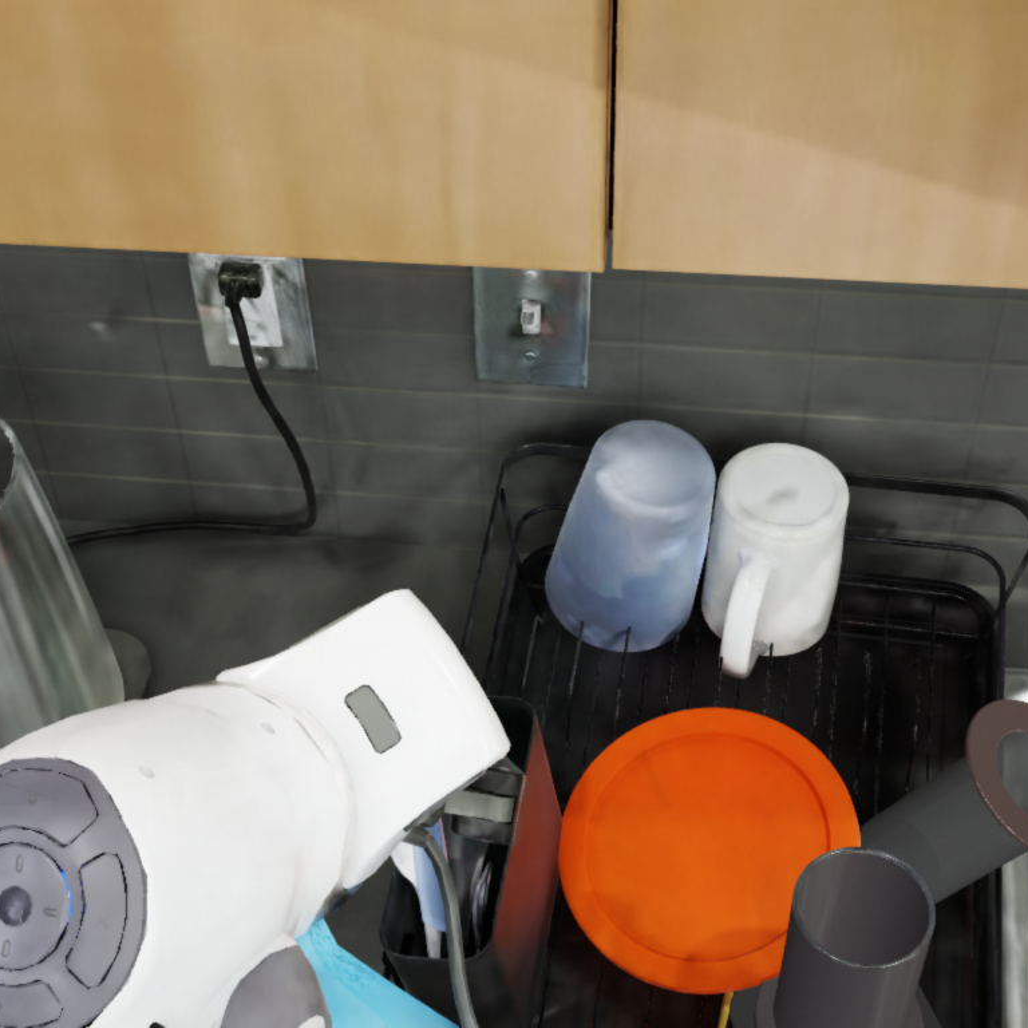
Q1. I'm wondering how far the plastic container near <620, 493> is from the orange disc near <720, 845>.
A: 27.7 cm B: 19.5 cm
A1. B

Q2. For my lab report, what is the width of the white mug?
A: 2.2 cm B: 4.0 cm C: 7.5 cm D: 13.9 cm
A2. C

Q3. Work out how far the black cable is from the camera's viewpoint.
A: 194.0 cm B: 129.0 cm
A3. B

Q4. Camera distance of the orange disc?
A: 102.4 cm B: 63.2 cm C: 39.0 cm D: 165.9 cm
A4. A

